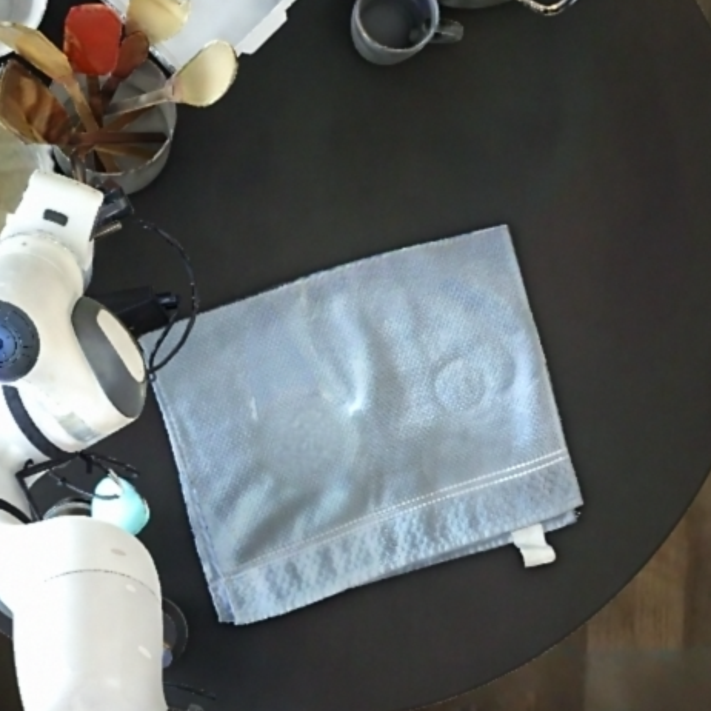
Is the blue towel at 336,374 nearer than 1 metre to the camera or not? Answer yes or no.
no
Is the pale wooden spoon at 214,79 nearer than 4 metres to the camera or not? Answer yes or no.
yes
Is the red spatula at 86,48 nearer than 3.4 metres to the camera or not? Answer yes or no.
yes
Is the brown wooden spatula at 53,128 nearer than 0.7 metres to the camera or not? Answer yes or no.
no
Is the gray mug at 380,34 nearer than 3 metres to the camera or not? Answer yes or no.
yes
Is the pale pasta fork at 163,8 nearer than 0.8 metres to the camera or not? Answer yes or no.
no
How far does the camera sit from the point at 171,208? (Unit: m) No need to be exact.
2.0
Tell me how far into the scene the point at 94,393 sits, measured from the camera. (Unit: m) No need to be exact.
1.5
